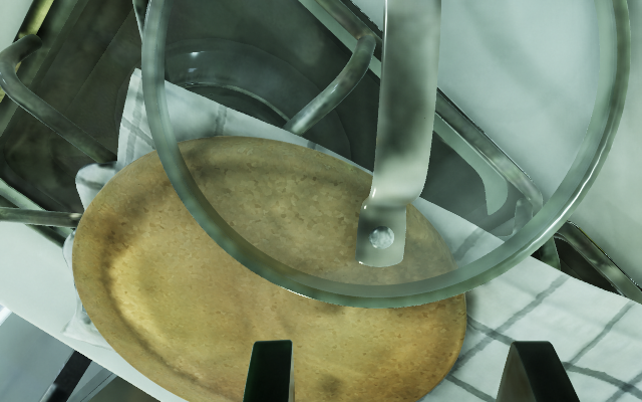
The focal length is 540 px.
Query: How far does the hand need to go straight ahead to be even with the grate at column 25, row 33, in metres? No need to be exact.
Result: 0.16
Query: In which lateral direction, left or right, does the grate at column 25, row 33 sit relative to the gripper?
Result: left
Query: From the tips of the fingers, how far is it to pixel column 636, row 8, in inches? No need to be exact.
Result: 6
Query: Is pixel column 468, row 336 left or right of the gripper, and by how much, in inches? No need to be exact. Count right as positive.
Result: 2
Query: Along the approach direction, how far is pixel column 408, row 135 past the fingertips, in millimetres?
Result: 61
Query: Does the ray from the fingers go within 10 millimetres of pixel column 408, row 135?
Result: no
